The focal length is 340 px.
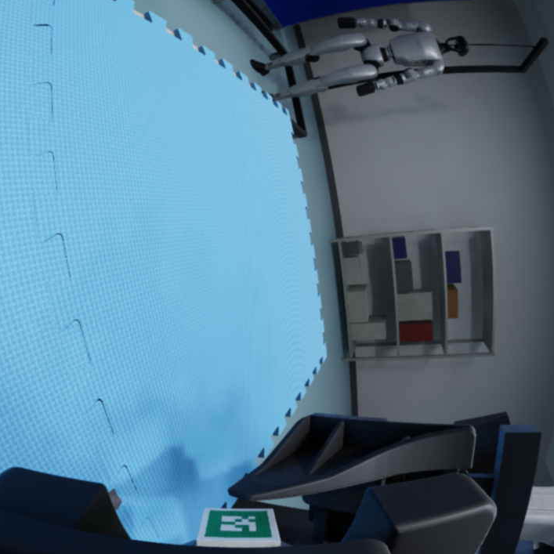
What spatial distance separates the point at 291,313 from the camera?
569 mm

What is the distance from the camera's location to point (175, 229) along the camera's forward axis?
0.30 metres

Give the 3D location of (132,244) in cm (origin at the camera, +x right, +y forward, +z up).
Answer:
(-11.2, 24.4, 2.8)

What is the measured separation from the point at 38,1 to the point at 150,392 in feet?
1.09

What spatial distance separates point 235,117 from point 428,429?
44.4 centimetres

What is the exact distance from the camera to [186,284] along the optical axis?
0.30 m

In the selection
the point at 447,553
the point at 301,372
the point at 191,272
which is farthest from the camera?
the point at 301,372

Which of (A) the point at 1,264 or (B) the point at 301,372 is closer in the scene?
(A) the point at 1,264

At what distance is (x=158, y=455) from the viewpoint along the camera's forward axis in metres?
0.24

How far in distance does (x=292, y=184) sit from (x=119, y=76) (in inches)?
17.55

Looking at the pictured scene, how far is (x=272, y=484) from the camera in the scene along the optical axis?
0.12 meters

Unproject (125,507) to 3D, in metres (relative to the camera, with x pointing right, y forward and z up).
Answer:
(-0.113, 0.191, -0.172)

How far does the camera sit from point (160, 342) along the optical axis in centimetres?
26.2

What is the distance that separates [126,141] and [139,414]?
221mm

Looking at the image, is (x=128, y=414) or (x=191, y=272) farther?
(x=191, y=272)

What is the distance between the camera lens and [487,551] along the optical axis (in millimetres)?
133

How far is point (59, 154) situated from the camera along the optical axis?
0.598 ft

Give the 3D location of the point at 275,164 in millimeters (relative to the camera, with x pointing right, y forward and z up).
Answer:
(-1, 571, 200)

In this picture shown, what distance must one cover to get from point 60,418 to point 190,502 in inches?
6.79

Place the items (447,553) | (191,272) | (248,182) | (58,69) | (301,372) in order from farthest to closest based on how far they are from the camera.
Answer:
(301,372) > (248,182) > (191,272) > (58,69) > (447,553)

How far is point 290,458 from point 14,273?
0.606 ft

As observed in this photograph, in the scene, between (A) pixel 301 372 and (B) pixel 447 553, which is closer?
(B) pixel 447 553

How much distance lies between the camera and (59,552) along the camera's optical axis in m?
0.02
